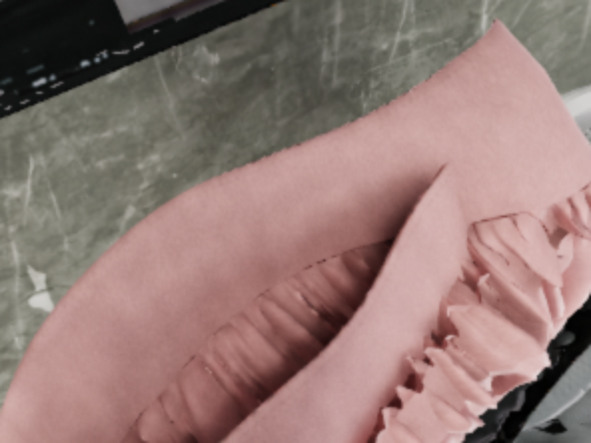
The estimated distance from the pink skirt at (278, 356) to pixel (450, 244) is 2 inches.
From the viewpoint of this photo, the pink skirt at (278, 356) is 5 inches away.
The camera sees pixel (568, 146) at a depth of 5 inches.
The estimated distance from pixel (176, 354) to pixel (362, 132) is 3 inches.
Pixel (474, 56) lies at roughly 5 inches from the camera.
